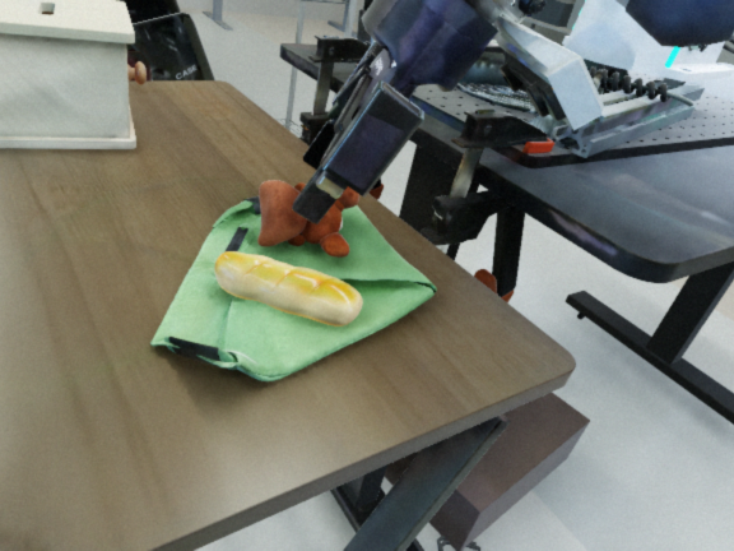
**What's the difference between how far the wooden box at (31, 56) is and how far the yellow bread roll at (286, 286) is from the camera?
a) 6.6 inches
b) 4.4 inches
c) 10.0 inches**
b

**In this picture, how far from the camera is the spot at (442, 14)?
a) 21.0 inches
b) 12.4 inches**
b

**does the camera sit more than 10 inches from the spot at (470, 165)
a) No
b) Yes**
b

